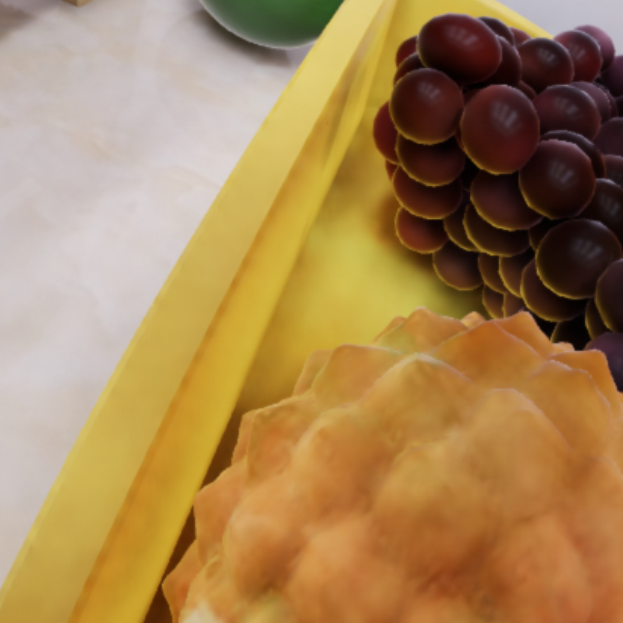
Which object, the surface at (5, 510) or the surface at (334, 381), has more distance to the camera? the surface at (5, 510)
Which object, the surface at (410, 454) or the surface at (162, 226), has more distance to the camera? the surface at (162, 226)
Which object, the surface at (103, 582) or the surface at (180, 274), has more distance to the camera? the surface at (180, 274)
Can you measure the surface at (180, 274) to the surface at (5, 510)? 7.6cm
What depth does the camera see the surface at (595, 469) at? 8.3cm
